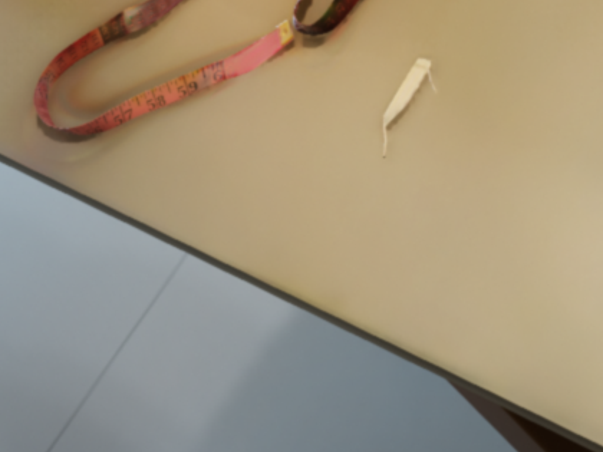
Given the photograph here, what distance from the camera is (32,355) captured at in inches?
136.72

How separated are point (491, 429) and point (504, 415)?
18.30 inches

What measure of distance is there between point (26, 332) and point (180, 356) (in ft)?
0.69

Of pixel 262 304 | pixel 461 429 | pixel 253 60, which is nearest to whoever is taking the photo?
pixel 253 60

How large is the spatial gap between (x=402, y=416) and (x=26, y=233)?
58.1cm

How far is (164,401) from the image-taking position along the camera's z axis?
10.958 ft

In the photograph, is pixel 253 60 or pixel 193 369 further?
pixel 193 369

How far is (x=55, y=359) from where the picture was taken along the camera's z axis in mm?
3452

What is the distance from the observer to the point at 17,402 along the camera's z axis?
344.7 centimetres

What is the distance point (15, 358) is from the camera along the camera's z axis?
3.48 m

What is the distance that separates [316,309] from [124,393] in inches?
48.56

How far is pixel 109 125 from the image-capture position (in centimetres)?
234.3

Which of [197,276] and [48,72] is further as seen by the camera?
[197,276]

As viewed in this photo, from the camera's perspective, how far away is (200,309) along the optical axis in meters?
3.38

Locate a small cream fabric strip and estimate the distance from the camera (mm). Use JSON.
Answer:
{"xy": [394, 108], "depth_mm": 2207}

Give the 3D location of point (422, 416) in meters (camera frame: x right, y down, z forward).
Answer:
(0.111, 0.175, 3.155)

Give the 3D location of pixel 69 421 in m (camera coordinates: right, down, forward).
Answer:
(-0.228, 0.192, 3.394)

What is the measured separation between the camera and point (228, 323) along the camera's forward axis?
335.0cm
